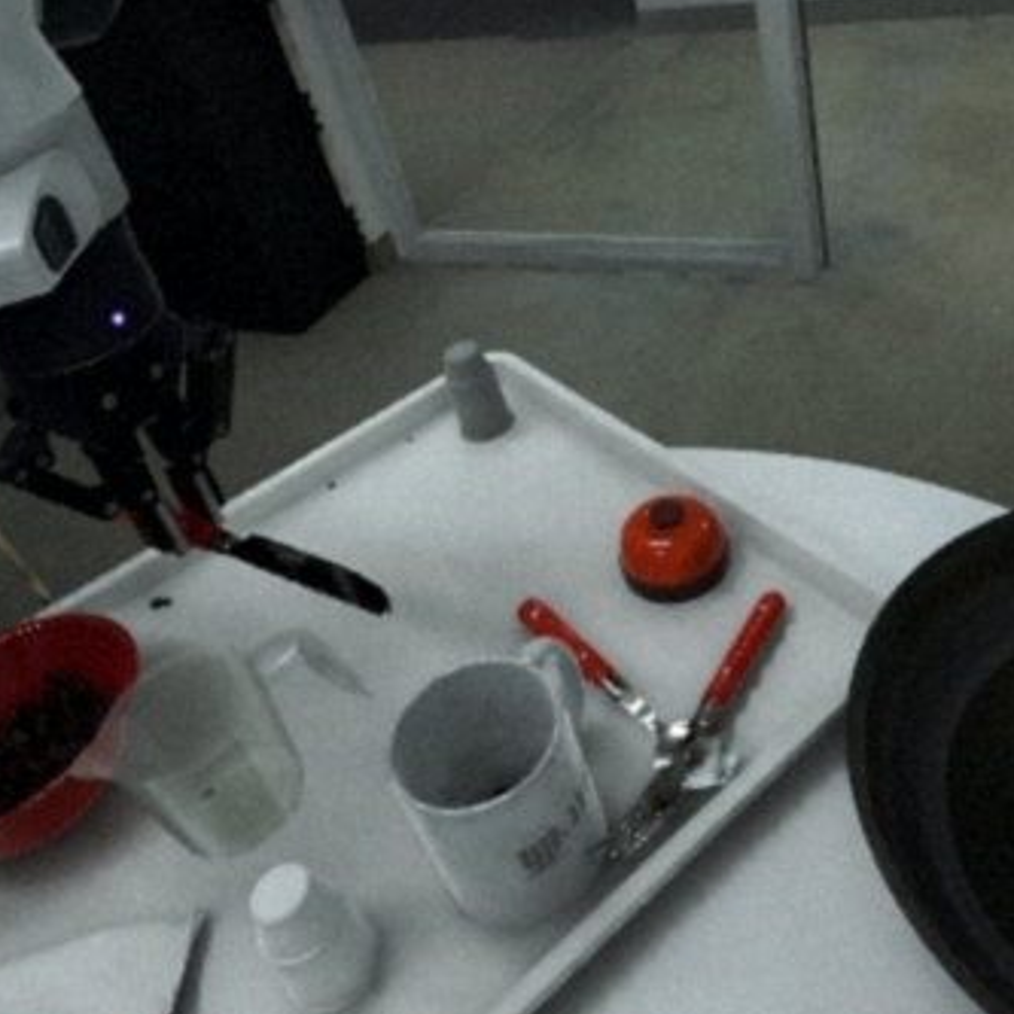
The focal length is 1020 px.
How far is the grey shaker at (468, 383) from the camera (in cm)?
79.6
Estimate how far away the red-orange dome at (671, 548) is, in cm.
62.8
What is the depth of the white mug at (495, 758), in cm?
46.5
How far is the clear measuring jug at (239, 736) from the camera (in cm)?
53.9
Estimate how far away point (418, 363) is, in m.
2.32
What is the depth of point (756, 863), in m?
0.49
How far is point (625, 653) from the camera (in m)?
0.60
